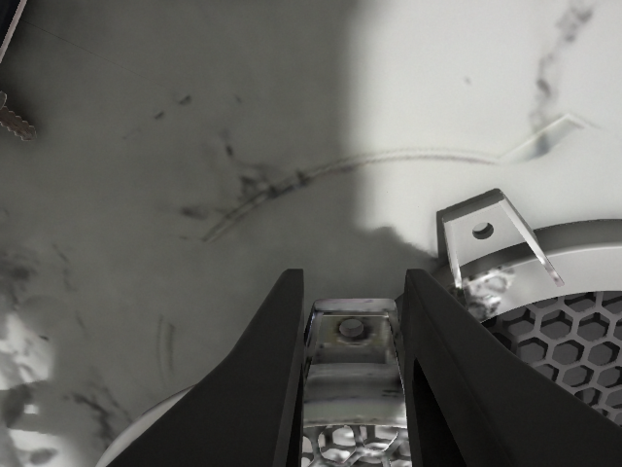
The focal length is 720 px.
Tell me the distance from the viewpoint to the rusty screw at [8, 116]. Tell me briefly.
12.8 centimeters.

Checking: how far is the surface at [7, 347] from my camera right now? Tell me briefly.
The surface at [7, 347] sits about 16.7 centimeters away.

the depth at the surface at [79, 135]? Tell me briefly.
I'd say 13.5 centimeters.

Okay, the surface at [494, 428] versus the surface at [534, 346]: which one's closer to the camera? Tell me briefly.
The nearer one is the surface at [494, 428].

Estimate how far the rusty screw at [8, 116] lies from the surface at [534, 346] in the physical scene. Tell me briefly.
They're about 12.1 centimeters apart.

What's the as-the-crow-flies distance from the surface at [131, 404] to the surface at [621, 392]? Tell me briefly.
Looks like 12.0 centimeters.

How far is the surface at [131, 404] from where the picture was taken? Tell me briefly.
17.9 centimeters.

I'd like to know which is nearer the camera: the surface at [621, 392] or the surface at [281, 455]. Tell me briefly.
The surface at [281, 455] is nearer.

